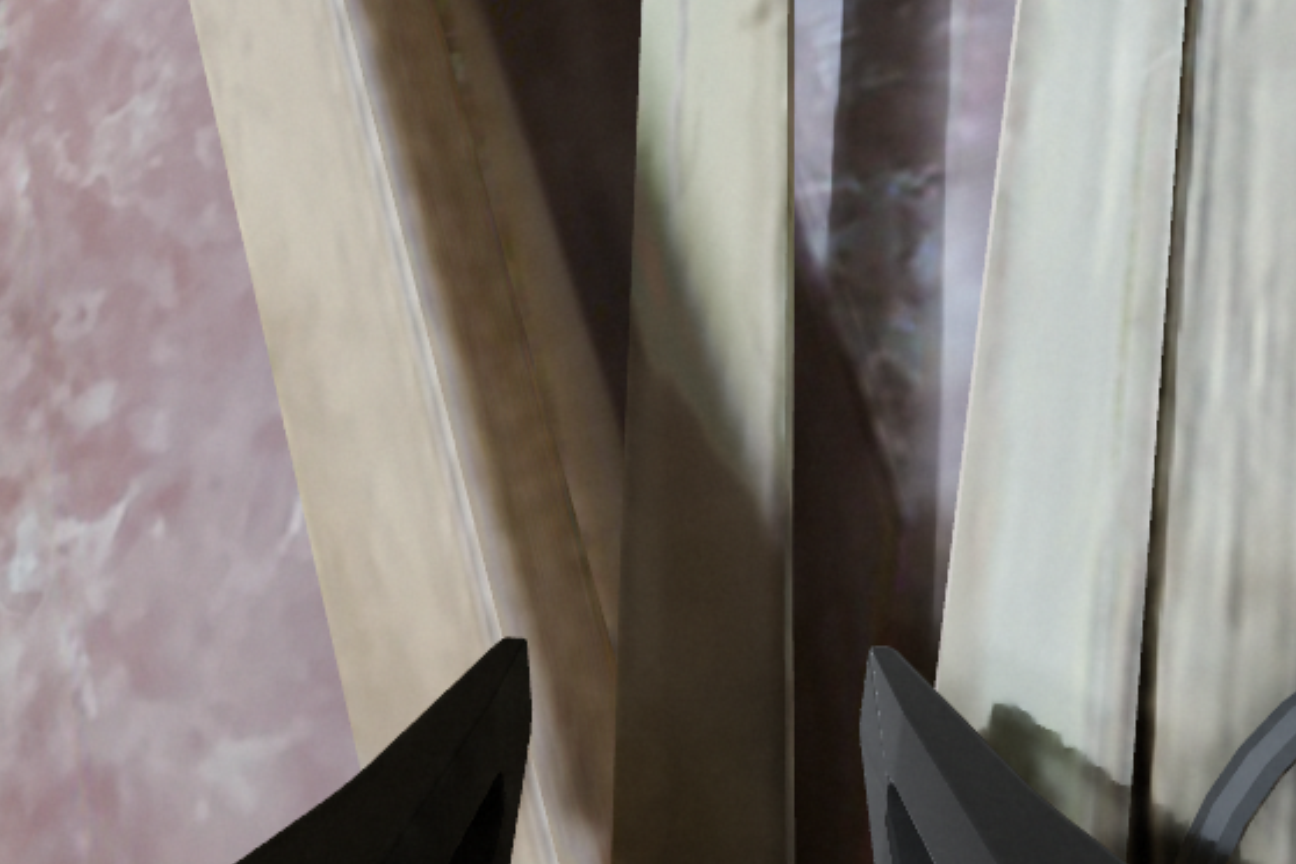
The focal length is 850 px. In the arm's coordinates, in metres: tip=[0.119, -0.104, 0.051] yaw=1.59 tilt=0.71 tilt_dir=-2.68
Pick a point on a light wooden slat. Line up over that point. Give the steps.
Light wooden slat: pixel (730, 447)
Going straight down, the gripper lands at: (747, 659)
Error right in the picture ≈ -0.002 m
Error up in the picture ≈ 0.031 m
Picture right, in the arm's axes = (cos(yaw), sin(yaw)) = (cos(1.59), sin(1.59)) = (-0.019, 1.000)
Picture up, in the arm's axes = (-sin(yaw), cos(yaw)) = (-1.000, -0.019)
Move = error right × picture right + error up × picture up = -0.002 × (-0.019, 1.000) + 0.031 × (-1.000, -0.019) = (-0.031, -0.003) m
Target = tip + move = (0.119, -0.104) + (-0.031, -0.003) = (0.088, -0.107) m
Length of the move = √((-0.031)² + (-0.003)²) = 0.031 m
Already lined up (within 0.02 m)? 0.031 ≥ 0.02, so no
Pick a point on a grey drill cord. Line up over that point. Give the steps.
Grey drill cord: pixel (1255, 760)
Going straight down, the gripper lands at: (747, 659)
Error right in the picture ≈ 0.073 m
Error up in the picture ≈ -0.015 m
Picture right, in the arm's axes = (cos(yaw), sin(yaw)) = (cos(1.59), sin(1.59)) = (-0.019, 1.000)
Picture up, in the arm's axes = (-sin(yaw), cos(yaw)) = (-1.000, -0.019)
Move = error right × picture right + error up × picture up = 0.073 × (-0.019, 1.000) + (-0.015) × (-1.000, -0.019) = (0.014, 0.073) m
Target = tip + move = (0.119, -0.104) + (0.014, 0.073) = (0.133, -0.031) m
Length of the move = √(0.014² + 0.073²) = 0.074 m
Already lined up (within 0.02 m)? 0.074 ≥ 0.02, so no
